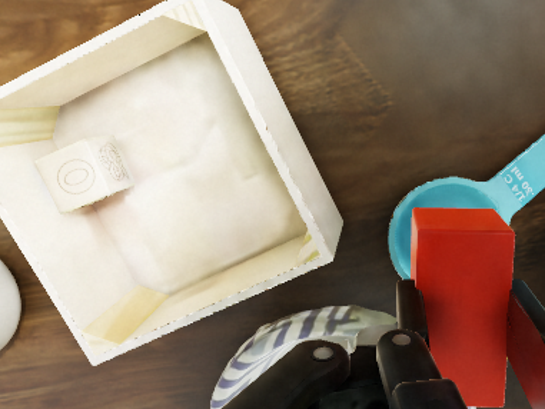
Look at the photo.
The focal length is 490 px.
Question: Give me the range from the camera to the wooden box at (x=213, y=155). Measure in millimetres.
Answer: 286mm

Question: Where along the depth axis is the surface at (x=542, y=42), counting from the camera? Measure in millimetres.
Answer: 237mm

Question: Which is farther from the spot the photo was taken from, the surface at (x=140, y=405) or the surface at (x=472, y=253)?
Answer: The surface at (x=140, y=405)

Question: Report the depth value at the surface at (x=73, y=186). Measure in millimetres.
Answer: 276mm

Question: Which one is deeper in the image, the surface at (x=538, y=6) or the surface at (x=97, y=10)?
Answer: The surface at (x=97, y=10)

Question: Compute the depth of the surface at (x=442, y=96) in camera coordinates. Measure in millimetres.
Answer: 255mm

